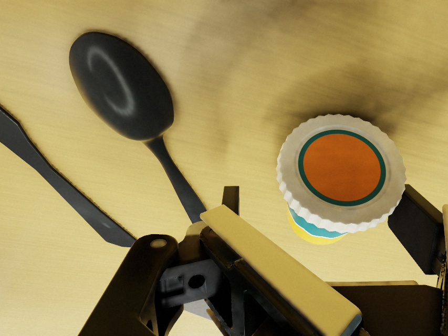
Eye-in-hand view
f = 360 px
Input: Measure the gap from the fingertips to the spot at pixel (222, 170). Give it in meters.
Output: 0.051 meters.
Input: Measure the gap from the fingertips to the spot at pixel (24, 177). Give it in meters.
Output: 0.156 meters.
